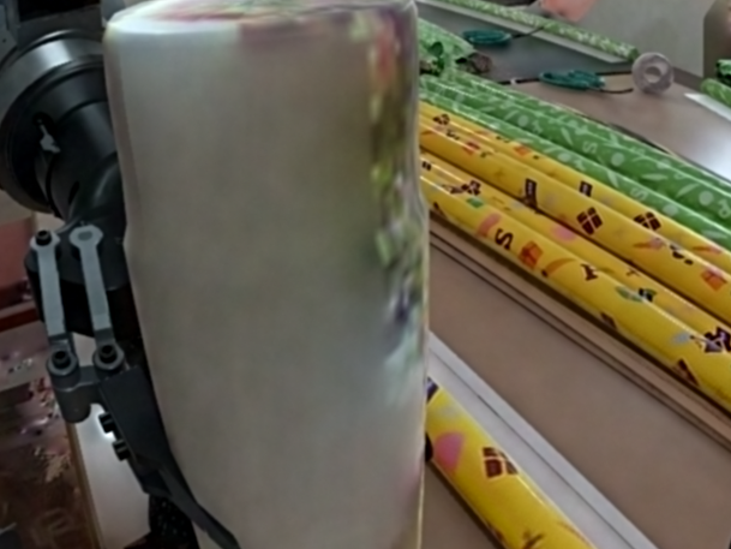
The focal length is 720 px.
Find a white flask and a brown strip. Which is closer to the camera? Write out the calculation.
White flask: pixel (327, 200), depth ≈ 12.1 cm
Brown strip: pixel (508, 279), depth ≈ 51.4 cm
Comparison: 12.1 < 51.4
Closer: white flask
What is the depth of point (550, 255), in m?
0.50
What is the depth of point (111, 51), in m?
0.11
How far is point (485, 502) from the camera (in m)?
0.33
